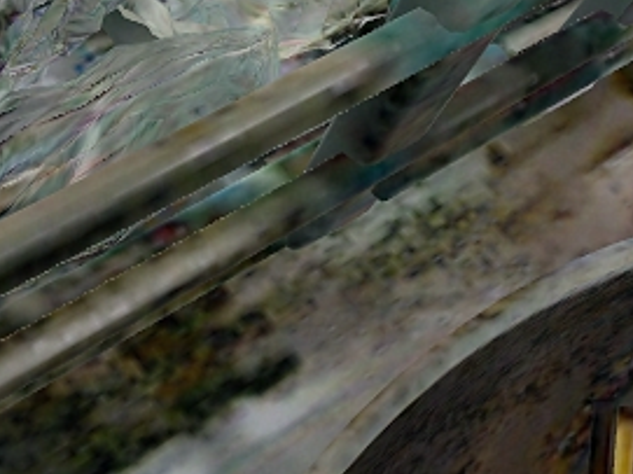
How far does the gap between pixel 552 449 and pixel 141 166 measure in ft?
0.62

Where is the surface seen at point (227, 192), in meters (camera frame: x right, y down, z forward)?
(-0.013, -0.007, 0.165)

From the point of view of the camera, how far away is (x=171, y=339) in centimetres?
28.7

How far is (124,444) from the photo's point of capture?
272mm

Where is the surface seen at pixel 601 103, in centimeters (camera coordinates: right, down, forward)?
(8.8, -4.1, 35.2)

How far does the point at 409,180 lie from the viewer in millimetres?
147

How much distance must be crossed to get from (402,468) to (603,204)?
135mm

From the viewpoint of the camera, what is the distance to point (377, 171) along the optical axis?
138 mm

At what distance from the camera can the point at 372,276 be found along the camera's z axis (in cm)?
30.8

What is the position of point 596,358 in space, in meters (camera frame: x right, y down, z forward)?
(0.061, 0.027, 0.249)

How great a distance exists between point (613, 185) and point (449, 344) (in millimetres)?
166

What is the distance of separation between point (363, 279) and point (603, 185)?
3.28 inches

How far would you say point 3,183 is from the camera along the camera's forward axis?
0.13 meters

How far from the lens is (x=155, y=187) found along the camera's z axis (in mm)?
96

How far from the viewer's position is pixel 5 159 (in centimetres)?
12.4

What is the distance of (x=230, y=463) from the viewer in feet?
0.90
